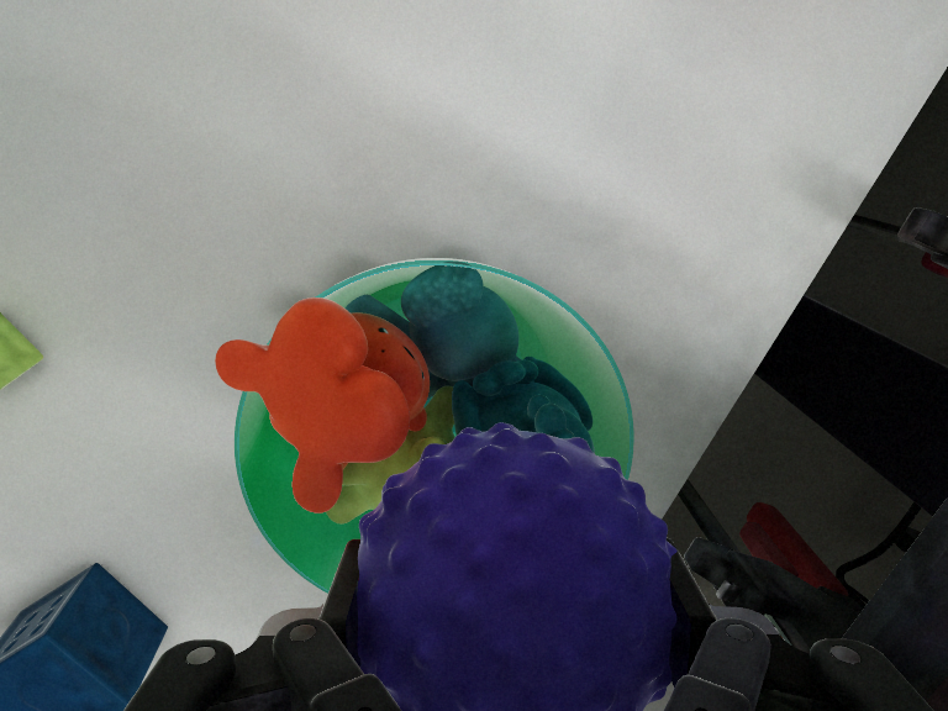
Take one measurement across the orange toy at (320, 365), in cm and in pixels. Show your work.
Real size ≈ 5.6 cm
Edge pixels: (287, 311), (380, 461)
Apparent size = √((380 - 287)² + (461 - 311)²) = 176 px
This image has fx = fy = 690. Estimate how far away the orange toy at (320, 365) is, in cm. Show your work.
Depth = focal length × real size / apparent size = 690 × 5.6 / 176 = 22.0 cm
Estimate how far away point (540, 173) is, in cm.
30.8
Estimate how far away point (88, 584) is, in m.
0.344
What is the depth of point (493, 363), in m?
0.286
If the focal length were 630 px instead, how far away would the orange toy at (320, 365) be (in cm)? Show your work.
Depth = focal length × real size / apparent size = 630 × 5.6 / 176 = 20.0 cm
